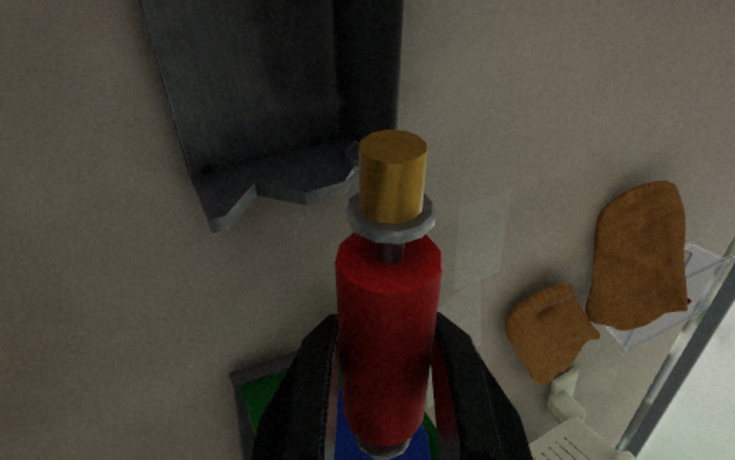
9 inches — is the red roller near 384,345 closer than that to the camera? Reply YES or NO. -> YES
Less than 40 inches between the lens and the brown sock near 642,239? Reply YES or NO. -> YES
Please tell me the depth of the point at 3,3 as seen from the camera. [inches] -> 6.3 inches
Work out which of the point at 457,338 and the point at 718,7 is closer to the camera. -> the point at 457,338
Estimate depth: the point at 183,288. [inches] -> 10.1 inches
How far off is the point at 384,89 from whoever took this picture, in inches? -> 7.5 inches
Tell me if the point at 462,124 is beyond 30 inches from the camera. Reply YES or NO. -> NO
